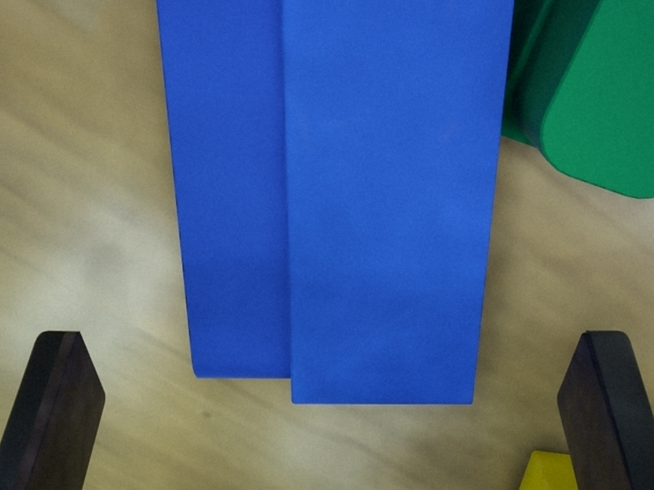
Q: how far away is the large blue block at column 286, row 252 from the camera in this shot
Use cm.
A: 13.3 centimetres
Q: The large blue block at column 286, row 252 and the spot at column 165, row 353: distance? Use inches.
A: 2.5 inches
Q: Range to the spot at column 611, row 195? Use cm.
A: 15.9 centimetres
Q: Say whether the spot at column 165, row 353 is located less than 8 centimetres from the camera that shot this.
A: no
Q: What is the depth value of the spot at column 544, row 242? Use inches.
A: 6.5 inches
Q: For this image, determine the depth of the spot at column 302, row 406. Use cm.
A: 18.6 centimetres
